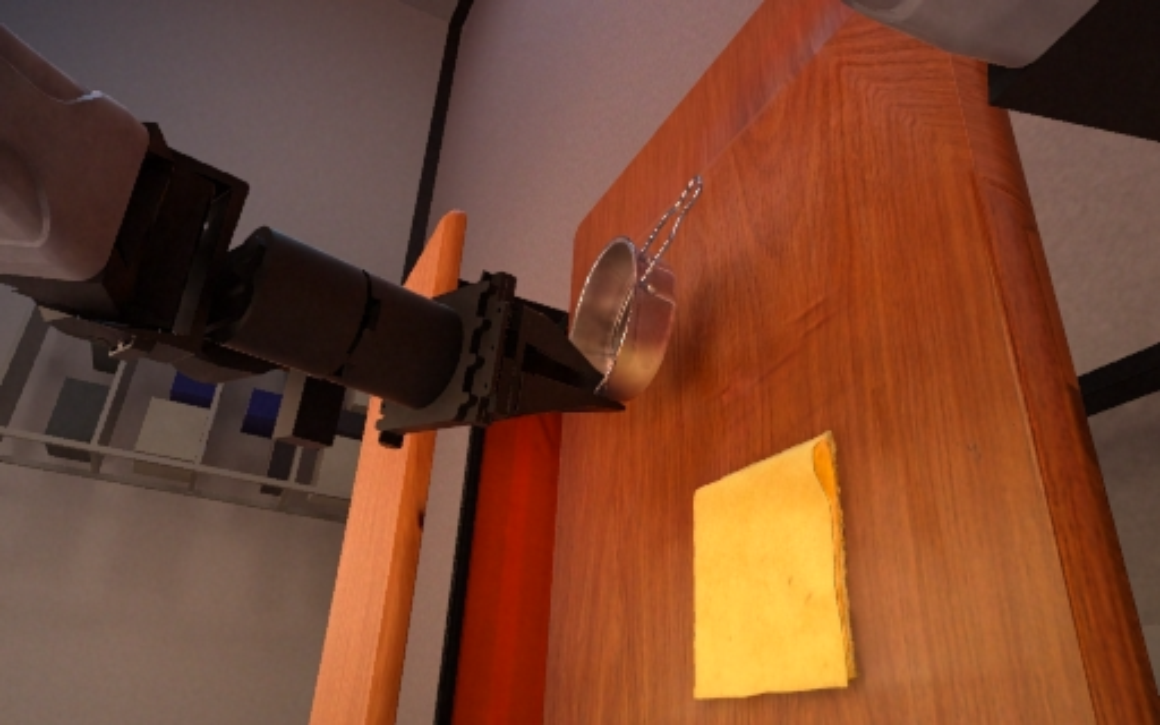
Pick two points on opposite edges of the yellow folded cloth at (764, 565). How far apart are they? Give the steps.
Physical size: about 10.4 cm
Edge pixels: (755, 462), (776, 692)
Size in pixels = sqrt((776 - 755)^2 + (692 - 462)^2) = 231 px
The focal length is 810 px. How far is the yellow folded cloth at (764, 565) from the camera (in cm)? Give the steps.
Depth = focal length * physical size / size in pixels = 810 * 10.4 / 231 = 36.5 cm
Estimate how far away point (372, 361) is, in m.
0.381
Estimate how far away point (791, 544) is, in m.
0.355
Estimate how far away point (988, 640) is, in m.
0.265
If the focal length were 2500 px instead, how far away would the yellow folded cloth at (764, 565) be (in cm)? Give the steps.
Depth = focal length * physical size / size in pixels = 2500 * 10.4 / 231 = 112.6 cm
